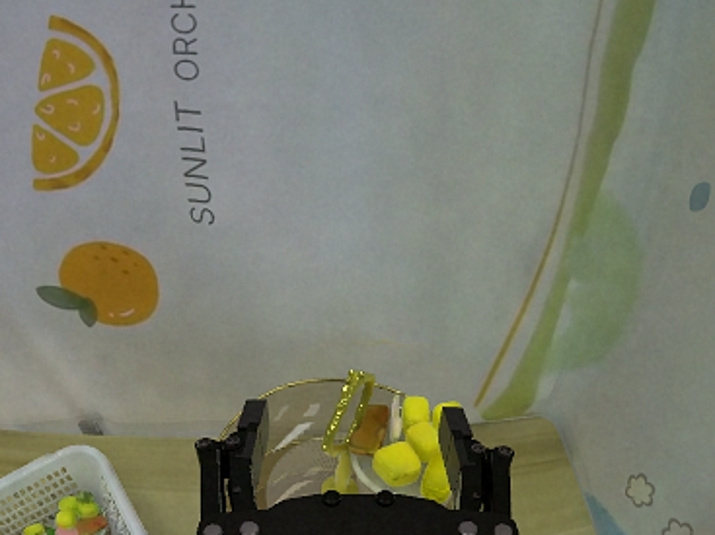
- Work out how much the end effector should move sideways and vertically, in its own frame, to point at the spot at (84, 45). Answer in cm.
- left 17.7 centimetres / up 17.8 centimetres
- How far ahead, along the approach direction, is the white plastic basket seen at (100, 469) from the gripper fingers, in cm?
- 15.5 centimetres
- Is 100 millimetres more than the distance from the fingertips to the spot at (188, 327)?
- no
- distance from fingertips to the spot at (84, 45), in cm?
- 28.7 centimetres
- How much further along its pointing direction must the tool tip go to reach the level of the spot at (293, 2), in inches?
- 6.3 inches
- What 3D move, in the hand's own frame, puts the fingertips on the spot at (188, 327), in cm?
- left 15.2 centimetres / down 7.4 centimetres / forward 22.3 centimetres
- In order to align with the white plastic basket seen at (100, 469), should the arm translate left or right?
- left
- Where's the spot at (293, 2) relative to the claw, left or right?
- left
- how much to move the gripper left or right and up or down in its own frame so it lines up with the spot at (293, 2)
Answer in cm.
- left 3.8 centimetres / up 19.3 centimetres
